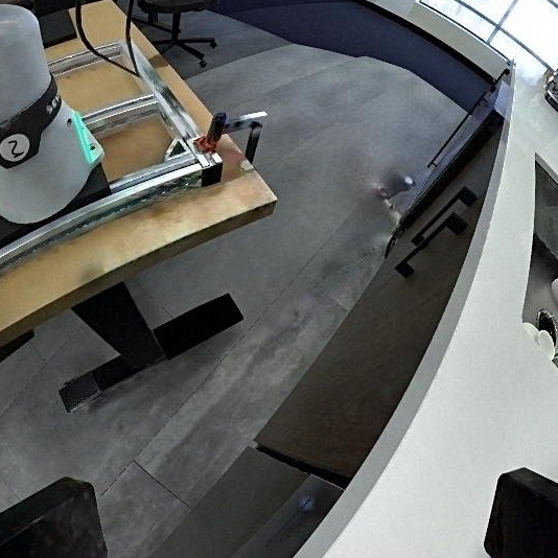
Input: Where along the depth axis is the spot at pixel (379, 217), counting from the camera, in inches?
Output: About 59.4 inches.
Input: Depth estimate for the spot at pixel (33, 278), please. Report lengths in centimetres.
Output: Looks like 32.8 centimetres.
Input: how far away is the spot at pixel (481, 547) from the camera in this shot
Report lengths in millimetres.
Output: The depth is 175 millimetres.
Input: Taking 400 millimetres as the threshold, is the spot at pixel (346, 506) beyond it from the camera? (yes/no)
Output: no
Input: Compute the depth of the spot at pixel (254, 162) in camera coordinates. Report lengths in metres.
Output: The depth is 1.488 metres.
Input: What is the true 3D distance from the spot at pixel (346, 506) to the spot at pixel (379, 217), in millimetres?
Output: Best guess: 1464 millimetres.
